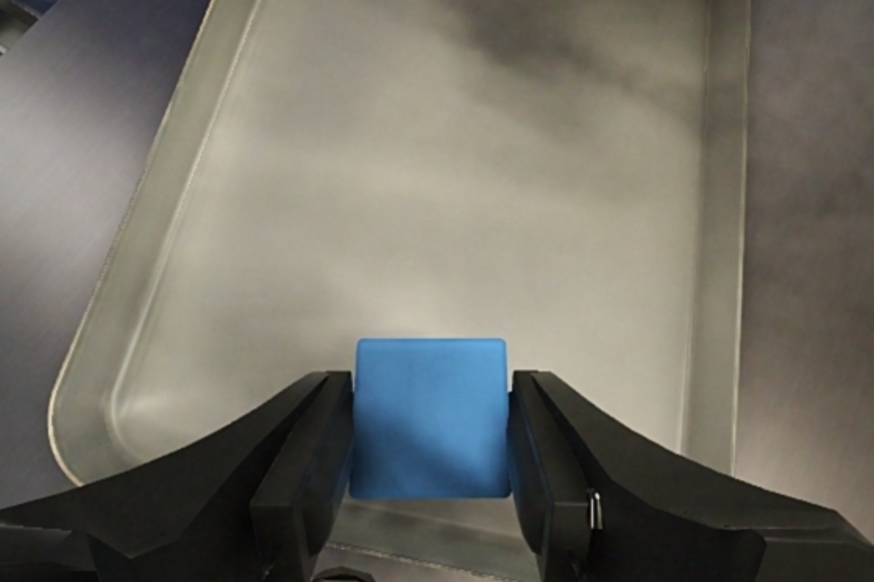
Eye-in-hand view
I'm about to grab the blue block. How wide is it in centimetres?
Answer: roughly 3.6 centimetres
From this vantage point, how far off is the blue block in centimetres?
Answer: roughly 10.0 centimetres
